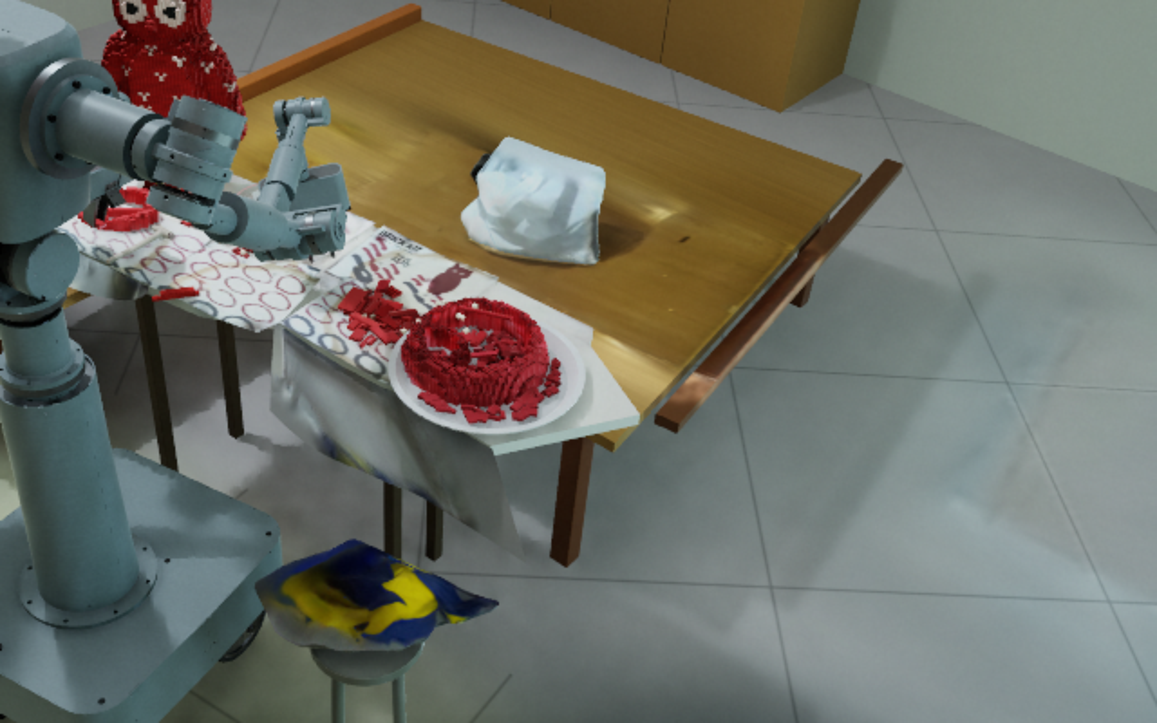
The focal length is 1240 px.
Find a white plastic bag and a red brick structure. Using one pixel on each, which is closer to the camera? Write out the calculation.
White plastic bag: at (534, 201), depth ≈ 315.0 cm
Red brick structure: at (447, 317), depth ≈ 235.7 cm
Comparison: 235.7 < 315.0
Closer to the camera: red brick structure
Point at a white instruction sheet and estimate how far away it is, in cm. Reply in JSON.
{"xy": [432, 270], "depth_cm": 253.9}
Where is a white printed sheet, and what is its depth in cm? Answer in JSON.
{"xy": [154, 264], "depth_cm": 246.4}
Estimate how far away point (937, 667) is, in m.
2.85
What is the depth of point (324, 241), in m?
1.97
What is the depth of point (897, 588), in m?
3.04
